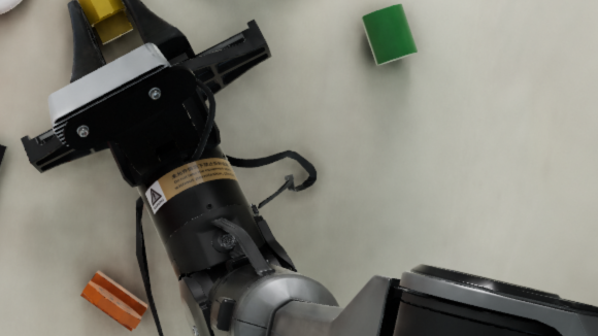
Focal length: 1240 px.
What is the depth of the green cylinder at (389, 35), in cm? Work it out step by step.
Actual size ≈ 3.4 cm
Opposite edges: (380, 9), (397, 59)
Apparent size = √((397 − 380)² + (59 − 9)²) = 53 px
Depth = focal length × actual size / apparent size = 1240 × 3.4 / 53 = 79.5 cm
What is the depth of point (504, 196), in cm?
80.8
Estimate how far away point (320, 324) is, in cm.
52.4
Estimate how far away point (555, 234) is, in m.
0.806
